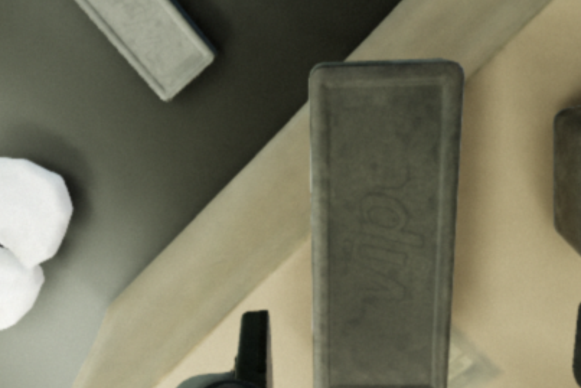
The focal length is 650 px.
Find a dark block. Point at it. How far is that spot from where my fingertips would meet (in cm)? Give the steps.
Where the fingertips would meet: at (416, 324), depth ≈ 17.2 cm
Dark block: at (366, 279), depth ≈ 23.3 cm
Forward = object depth - fingertip depth = 23.3 - 17.2 = 6.1 cm
Right of the fingertips ≈ -0.6 cm
Down from the fingertips ≈ -0.8 cm
Straight-line distance = sqrt(forward^2 + right^2 + down^2) = sqrt(6.1^2 + (-0.6)^2 + (-0.8)^2) = 6.2 cm
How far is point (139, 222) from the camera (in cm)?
53.6
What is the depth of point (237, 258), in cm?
33.3
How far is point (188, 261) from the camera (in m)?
0.42
